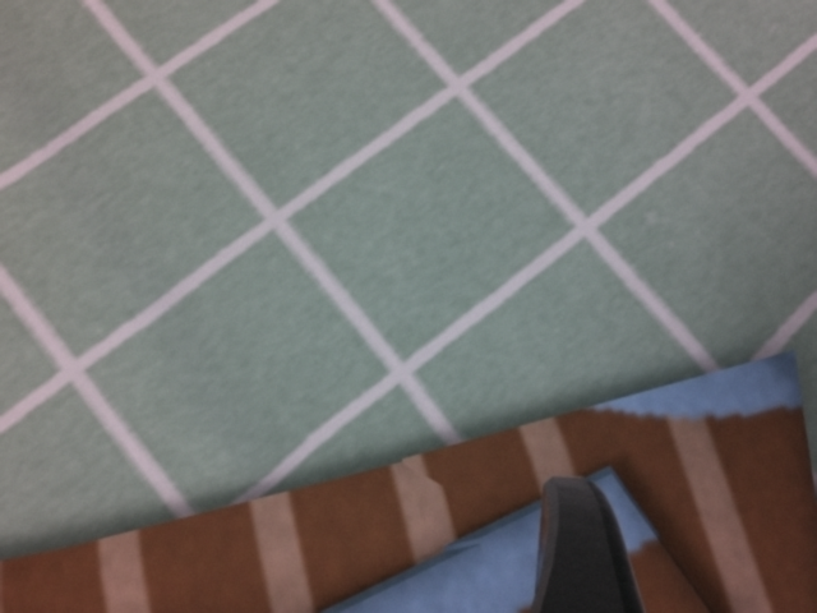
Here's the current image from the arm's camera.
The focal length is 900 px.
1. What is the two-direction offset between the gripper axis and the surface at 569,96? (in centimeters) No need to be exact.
left by 1 cm, then up by 4 cm
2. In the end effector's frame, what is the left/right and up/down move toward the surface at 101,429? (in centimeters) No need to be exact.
left by 10 cm, then down by 1 cm
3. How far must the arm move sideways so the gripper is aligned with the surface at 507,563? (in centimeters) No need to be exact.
left by 3 cm
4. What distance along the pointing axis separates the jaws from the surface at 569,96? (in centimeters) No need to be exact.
9 cm
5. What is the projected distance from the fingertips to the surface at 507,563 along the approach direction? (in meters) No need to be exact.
0.03 m
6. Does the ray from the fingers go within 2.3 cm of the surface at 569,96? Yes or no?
no
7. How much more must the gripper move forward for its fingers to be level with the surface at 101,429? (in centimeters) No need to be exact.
5 cm
